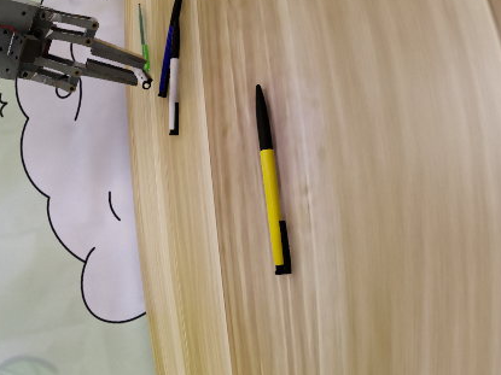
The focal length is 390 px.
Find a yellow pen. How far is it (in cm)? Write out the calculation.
Location: (264, 130)
Edge pixels: (260, 85), (283, 274)
Size in the image = √((283 − 260)² + (274 − 85)²) = 190 px
True size ≈ 14.0 cm
Depth = focal length × true size / size in the image = 390 × 14.0 / 190 = 28.7 cm
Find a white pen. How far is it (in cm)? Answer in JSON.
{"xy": [175, 31], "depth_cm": 39.1}
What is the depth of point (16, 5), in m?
0.277
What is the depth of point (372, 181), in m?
0.199
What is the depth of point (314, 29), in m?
0.218
